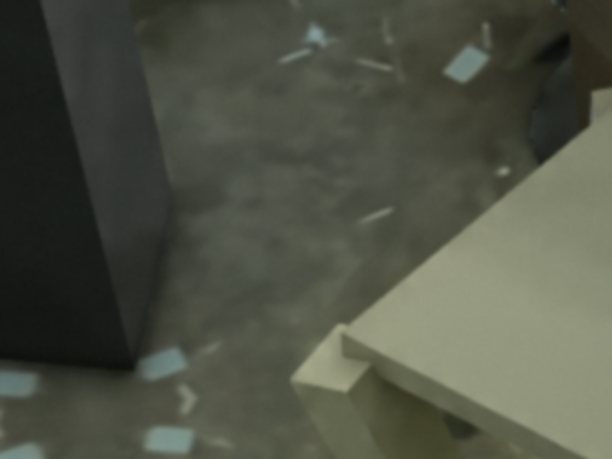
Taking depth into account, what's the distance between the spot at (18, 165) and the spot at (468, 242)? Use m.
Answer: 0.41 m
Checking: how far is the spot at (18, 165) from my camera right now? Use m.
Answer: 2.47 m
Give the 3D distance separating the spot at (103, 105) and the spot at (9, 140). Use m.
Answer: 0.08 m
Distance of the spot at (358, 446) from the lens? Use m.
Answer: 2.18 m
